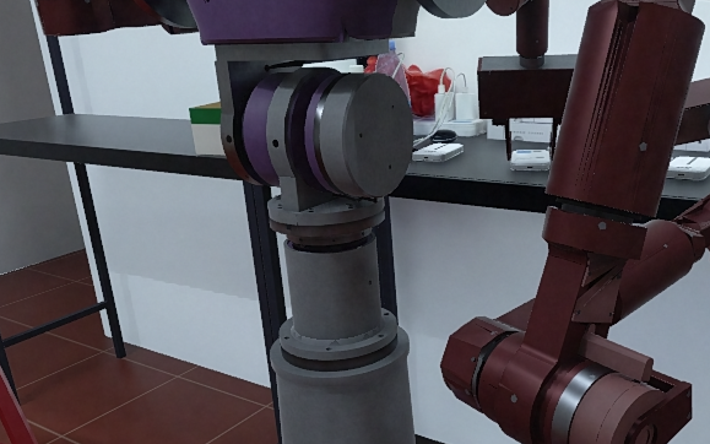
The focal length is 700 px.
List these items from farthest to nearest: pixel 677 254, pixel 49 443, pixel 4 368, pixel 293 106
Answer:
pixel 4 368, pixel 49 443, pixel 293 106, pixel 677 254

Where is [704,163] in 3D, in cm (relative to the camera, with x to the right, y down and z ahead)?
(51.9, -8.8, 100.3)

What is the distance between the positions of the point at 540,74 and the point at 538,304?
2.169 ft

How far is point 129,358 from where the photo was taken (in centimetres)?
253.6

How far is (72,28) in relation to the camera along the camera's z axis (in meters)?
0.915

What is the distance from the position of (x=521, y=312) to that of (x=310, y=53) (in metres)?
0.307

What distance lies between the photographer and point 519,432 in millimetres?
441

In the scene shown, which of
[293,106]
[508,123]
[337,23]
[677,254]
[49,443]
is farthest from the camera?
[49,443]

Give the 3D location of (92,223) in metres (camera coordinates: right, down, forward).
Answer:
(-0.839, 0.013, 2.416)

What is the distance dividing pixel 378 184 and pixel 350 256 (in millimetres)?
86

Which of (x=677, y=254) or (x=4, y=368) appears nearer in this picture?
(x=677, y=254)

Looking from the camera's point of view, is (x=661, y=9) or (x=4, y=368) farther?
(x=4, y=368)

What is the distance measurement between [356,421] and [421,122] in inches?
34.84

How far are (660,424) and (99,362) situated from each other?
240.0 cm

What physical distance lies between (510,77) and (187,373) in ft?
5.595

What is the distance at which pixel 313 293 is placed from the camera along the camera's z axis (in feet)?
2.475

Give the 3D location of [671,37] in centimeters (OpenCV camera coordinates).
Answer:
(18.6, -10.9, 40.4)

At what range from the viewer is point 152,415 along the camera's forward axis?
2137mm

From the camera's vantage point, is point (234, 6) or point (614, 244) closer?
point (614, 244)

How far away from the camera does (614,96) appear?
41.3 centimetres

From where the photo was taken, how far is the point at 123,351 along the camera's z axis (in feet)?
8.351

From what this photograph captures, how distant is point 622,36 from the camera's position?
1.352 ft

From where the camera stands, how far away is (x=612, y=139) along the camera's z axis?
41.2cm
